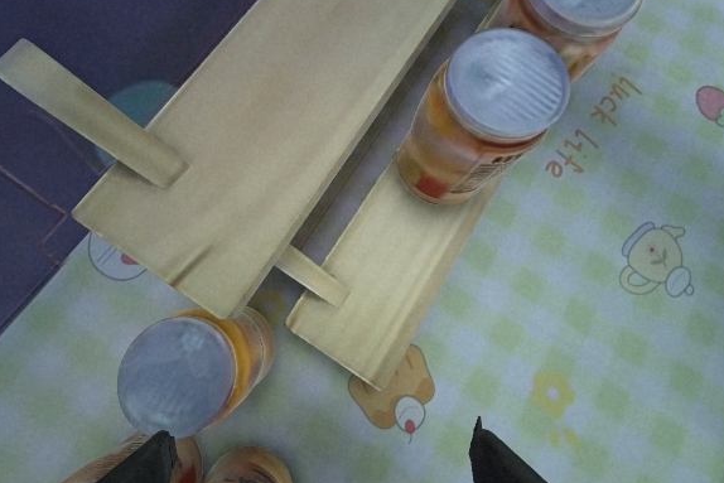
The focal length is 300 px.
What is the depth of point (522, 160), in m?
0.275
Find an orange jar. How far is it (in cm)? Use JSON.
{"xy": [444, 154], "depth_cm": 15.7}
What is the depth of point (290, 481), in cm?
21.2
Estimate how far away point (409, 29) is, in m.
0.143
